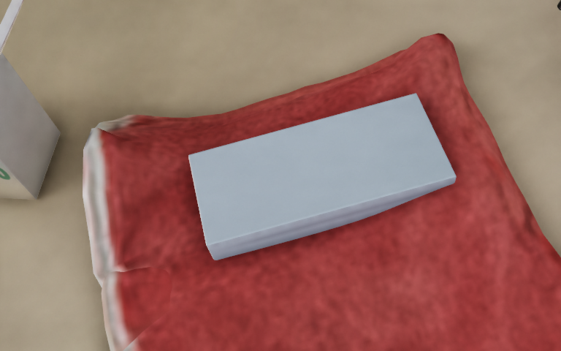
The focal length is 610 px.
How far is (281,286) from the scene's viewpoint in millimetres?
261

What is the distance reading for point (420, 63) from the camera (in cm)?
30.5

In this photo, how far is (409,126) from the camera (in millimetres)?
279

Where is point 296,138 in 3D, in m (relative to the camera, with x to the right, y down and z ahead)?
(0.007, -0.017, 0.282)

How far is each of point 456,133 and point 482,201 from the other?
3.8 cm

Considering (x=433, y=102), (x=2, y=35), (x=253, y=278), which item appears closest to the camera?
(x=2, y=35)

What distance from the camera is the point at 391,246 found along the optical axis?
10.34 inches

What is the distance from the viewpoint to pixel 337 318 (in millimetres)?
254

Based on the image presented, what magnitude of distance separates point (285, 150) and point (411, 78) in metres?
0.07

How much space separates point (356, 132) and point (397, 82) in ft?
0.14

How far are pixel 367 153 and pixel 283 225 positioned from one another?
0.05 m

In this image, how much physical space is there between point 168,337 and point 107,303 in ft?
0.10

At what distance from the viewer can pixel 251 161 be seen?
10.96 inches

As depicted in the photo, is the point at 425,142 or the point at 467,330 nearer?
the point at 467,330

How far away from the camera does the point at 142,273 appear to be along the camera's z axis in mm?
271

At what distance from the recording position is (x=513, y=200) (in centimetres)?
26.2

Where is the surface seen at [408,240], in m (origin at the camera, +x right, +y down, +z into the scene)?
(0.055, 0.028, 0.261)

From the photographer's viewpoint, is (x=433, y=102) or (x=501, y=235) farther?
(x=433, y=102)

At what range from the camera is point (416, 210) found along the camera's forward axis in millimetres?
266

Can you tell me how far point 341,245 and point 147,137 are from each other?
11.1cm

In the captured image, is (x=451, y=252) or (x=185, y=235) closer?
(x=451, y=252)

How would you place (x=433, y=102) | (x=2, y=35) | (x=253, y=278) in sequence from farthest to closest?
(x=433, y=102) → (x=253, y=278) → (x=2, y=35)

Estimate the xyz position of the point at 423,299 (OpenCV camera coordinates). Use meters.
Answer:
(0.059, 0.051, 0.252)
